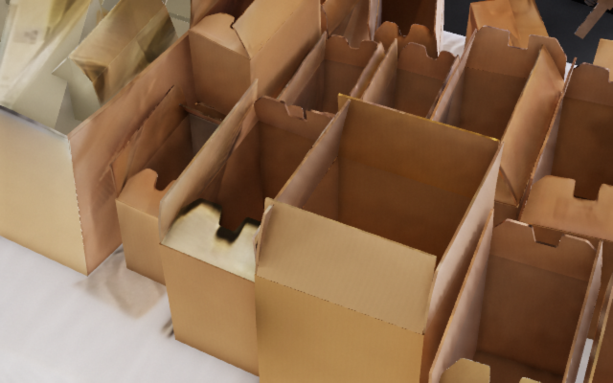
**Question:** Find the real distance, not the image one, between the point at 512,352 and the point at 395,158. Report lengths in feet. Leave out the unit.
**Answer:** 0.9

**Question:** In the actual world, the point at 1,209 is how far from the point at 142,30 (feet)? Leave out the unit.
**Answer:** 0.9

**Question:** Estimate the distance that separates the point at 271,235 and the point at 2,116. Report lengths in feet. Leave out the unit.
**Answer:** 1.3

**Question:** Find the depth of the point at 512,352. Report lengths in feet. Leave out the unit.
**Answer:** 4.5

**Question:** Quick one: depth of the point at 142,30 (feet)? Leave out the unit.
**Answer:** 4.7

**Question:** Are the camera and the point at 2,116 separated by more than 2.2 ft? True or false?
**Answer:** True

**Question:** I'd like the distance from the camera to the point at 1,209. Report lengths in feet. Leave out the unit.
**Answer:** 4.9

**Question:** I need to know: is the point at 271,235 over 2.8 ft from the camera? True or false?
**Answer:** True

